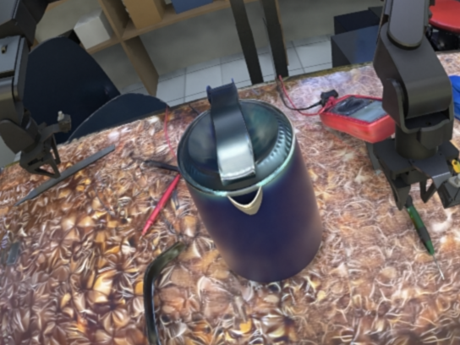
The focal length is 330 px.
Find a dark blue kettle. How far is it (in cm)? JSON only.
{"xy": [223, 167], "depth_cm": 28.6}
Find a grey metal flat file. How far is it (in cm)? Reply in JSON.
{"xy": [41, 190], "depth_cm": 65.1}
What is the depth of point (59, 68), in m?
1.330
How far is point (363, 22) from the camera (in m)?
1.383
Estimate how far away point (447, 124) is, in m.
0.331
